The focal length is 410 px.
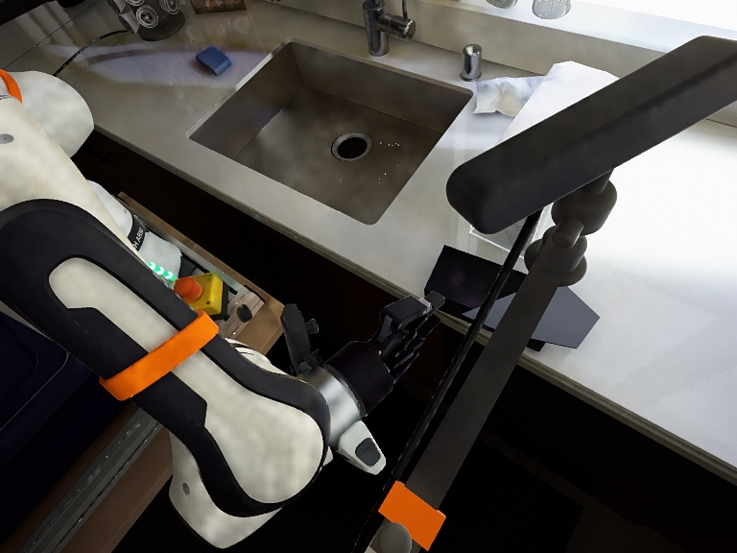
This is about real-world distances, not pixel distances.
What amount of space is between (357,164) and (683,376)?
2.678 ft

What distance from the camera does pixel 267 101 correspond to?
116.1cm

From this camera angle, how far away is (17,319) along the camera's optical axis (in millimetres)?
226

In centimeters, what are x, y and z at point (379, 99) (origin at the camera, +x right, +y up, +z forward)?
(3.0, 47.9, 111.2)

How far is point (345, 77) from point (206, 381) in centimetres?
105.8

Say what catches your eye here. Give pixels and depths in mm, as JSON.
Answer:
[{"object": "blue sponge", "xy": [219, 59], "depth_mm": 1081}, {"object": "faucet lever handle", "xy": [406, 29], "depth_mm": 902}]

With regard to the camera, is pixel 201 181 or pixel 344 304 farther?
pixel 344 304

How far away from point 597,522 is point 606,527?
0.026 meters

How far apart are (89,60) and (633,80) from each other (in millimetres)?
1490

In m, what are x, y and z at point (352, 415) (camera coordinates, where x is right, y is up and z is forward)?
(-0.016, -0.141, 0.419)

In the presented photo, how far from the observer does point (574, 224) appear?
0.837ft

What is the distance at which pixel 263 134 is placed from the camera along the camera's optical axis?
1.182 metres

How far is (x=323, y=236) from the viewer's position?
30.87 inches

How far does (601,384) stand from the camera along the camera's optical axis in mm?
587

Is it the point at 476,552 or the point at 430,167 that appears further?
the point at 476,552

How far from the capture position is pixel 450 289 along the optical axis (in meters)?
0.626

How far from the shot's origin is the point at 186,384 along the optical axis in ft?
0.812

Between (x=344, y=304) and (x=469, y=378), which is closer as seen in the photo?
(x=469, y=378)
